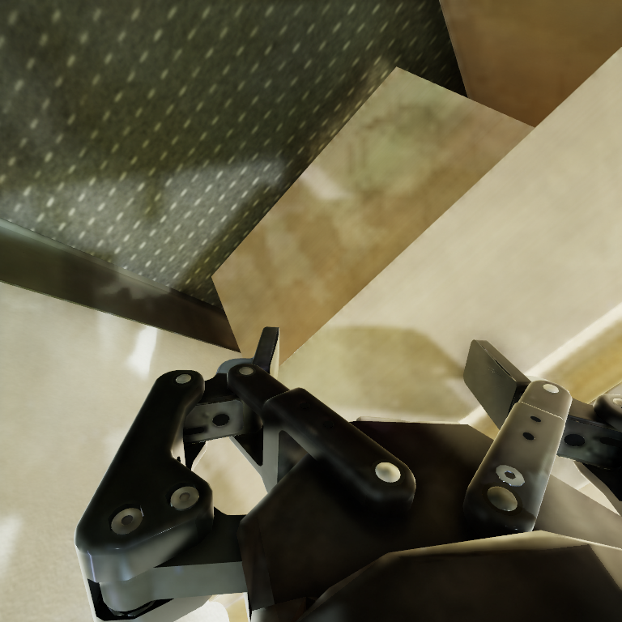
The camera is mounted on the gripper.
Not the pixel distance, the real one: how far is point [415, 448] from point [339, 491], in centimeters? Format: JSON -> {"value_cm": 2.4}
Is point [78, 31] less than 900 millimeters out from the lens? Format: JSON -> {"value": true}
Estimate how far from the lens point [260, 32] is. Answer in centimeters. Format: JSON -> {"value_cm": 42.2}
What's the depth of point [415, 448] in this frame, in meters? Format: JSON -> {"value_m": 0.087}
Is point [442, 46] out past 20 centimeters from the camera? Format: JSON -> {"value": true}
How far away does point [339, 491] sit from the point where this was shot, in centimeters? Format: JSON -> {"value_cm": 7.4}
